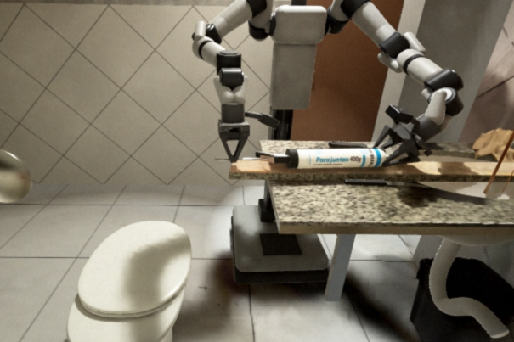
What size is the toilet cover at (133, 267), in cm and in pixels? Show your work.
Actual span ≈ 39.4 cm
Edge pixels: (83, 267), (189, 267)
Span in the image = 189 - 83 = 106 px
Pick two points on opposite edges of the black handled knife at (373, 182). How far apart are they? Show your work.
Actual span ≈ 18.5 cm
Edge pixels: (343, 181), (419, 184)
Span in the image = sqrt((419 - 343)^2 + (184 - 181)^2) = 76 px
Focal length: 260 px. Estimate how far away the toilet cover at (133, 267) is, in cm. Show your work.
Depth = focal length * actual span / span in the image = 260 * 39.4 / 106 = 96.6 cm
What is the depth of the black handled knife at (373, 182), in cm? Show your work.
Depth = focal length * actual span / span in the image = 260 * 18.5 / 76 = 63.3 cm
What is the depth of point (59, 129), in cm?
207.1
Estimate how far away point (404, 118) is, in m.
0.587
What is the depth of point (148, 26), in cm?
178.6
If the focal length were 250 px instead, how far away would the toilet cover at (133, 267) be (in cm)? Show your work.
Depth = focal length * actual span / span in the image = 250 * 39.4 / 106 = 92.9 cm
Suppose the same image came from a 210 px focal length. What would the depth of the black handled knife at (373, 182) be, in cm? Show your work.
Depth = focal length * actual span / span in the image = 210 * 18.5 / 76 = 51.1 cm
